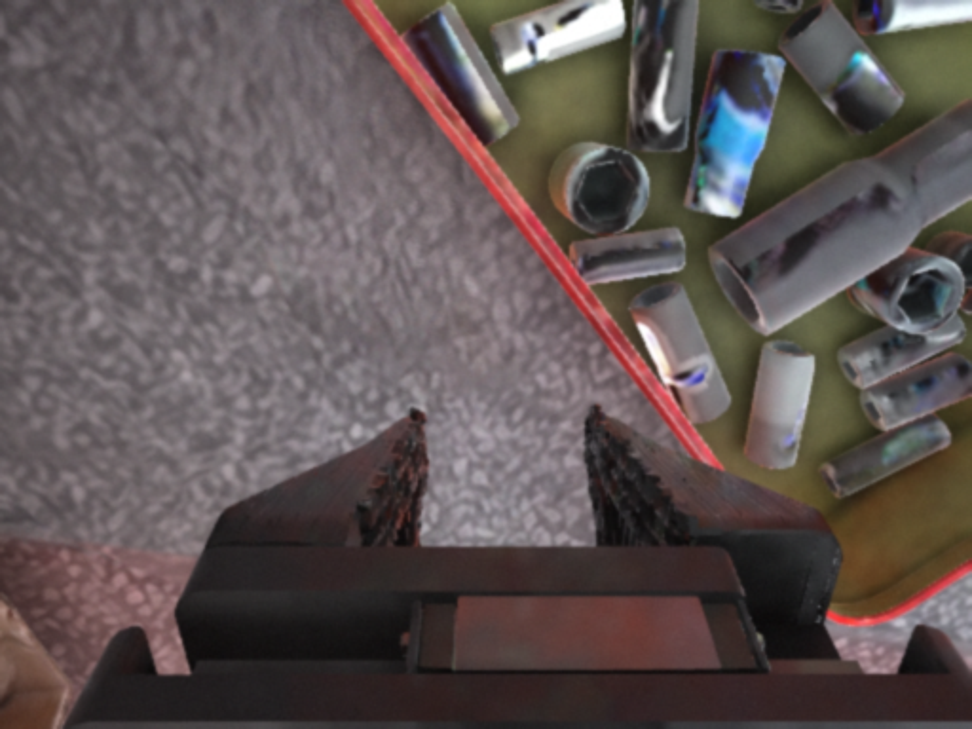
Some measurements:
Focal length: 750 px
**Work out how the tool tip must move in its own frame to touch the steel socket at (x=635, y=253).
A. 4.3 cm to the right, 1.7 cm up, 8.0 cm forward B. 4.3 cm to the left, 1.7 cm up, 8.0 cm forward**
A

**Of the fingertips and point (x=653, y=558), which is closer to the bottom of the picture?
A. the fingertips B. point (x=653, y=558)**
B

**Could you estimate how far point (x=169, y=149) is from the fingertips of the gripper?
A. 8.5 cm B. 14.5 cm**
B

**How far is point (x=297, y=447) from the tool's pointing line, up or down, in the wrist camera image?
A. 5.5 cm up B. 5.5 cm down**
B

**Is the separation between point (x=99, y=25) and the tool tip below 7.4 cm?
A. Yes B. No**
B

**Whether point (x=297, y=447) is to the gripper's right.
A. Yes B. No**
B

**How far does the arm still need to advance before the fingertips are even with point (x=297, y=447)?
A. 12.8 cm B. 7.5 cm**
B

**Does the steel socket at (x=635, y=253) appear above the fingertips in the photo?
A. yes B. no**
A

